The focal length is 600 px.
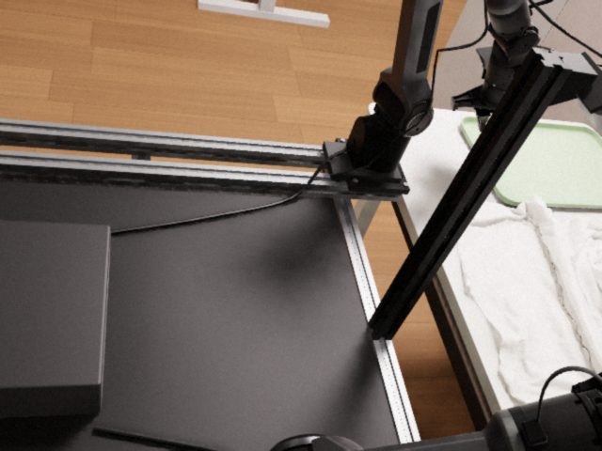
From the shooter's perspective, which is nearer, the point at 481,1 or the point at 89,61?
the point at 481,1

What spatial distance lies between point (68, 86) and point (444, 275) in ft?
5.748

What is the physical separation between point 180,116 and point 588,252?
1.609m

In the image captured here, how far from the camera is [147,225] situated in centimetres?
88.2

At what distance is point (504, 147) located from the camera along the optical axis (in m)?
0.607

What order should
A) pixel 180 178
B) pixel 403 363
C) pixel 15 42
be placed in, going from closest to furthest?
pixel 180 178 < pixel 403 363 < pixel 15 42

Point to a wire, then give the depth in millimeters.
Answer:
(254, 208), 961 millimeters

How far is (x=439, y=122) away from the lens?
1308mm

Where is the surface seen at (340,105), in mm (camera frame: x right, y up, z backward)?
(168, 515, -2585)

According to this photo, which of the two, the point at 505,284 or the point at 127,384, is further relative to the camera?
the point at 505,284

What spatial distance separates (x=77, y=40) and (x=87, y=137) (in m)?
1.701

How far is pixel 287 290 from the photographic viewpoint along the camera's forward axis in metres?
0.875

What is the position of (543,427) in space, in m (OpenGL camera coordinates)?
(0.168, -0.140, -0.416)

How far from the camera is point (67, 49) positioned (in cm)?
238.0

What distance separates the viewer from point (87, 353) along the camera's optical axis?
66.2 cm

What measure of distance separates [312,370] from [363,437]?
10.6 cm

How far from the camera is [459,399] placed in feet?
5.712

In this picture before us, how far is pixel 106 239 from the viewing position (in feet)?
2.531
